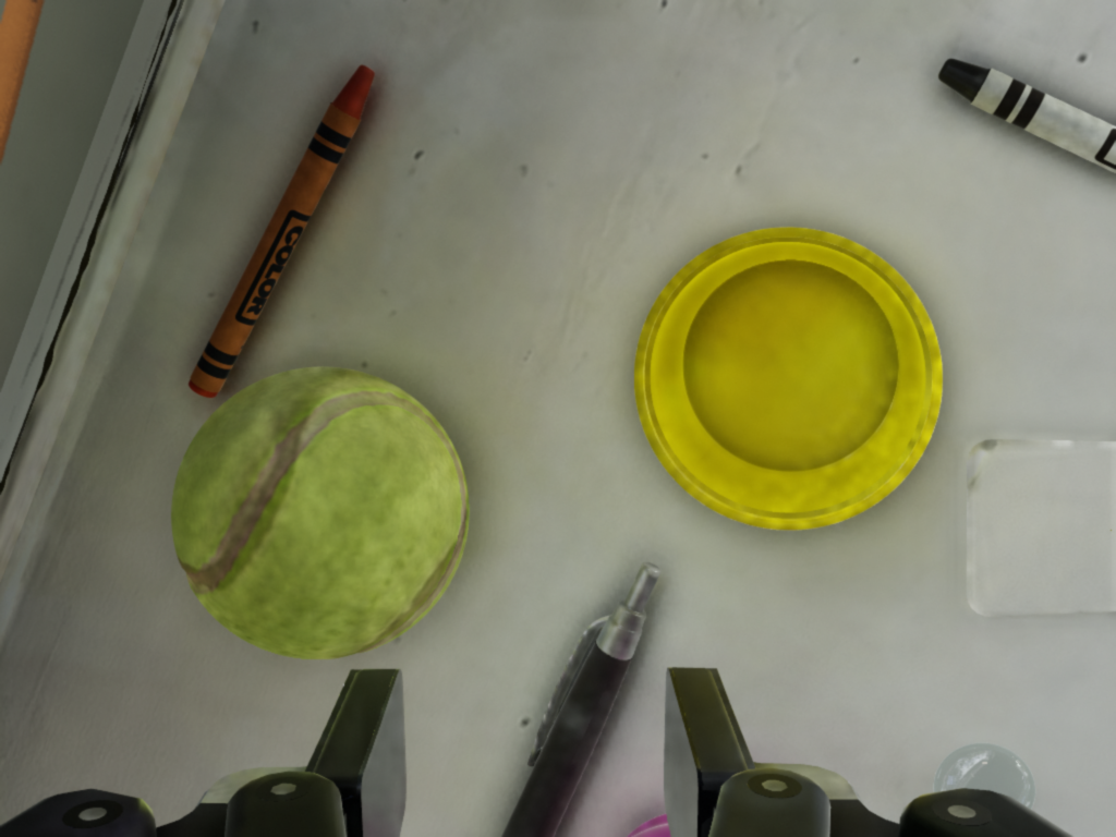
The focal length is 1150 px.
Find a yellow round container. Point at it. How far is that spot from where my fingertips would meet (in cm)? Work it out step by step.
Where the fingertips would meet: at (537, 727), depth ≈ 17.1 cm
Yellow round container: at (844, 411), depth ≈ 25.0 cm
Forward = object depth - fingertip depth = 25.0 - 17.1 = 7.9 cm
Right of the fingertips ≈ 6.5 cm
Down from the fingertips ≈ -4.8 cm
Straight-line distance = √(forward² + right² + down²) = √(7.9² + 6.5² + (-4.8)²) = 11.3 cm
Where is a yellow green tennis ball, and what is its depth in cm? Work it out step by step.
Pixel: (359, 466)
Edges: (171, 512), (469, 512)
Apparent span = 469 - 171 = 298 px
True span ≈ 6.1 cm
Depth = focal length · true span / apparent span = 1150 · 6.1 / 298 = 23.5 cm
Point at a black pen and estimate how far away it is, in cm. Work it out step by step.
Pixel: (567, 750)
Edges: (554, 690), (609, 713)
Apparent span = √((609 - 554)² + (713 - 690)²) = 60 px
True span ≈ 1.4 cm
Depth = focal length · true span / apparent span = 1150 · 1.4 / 60 = 26.8 cm
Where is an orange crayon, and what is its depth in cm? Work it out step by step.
Pixel: (284, 231)
Edges: (198, 394), (368, 67)
Apparent span = √((368 - 198)² + (394 - 67)²) = 369 px
True span ≈ 8.9 cm
Depth = focal length · true span / apparent span = 1150 · 8.9 / 369 = 27.7 cm
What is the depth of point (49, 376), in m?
0.289
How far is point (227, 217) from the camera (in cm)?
28.1
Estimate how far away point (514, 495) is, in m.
0.276
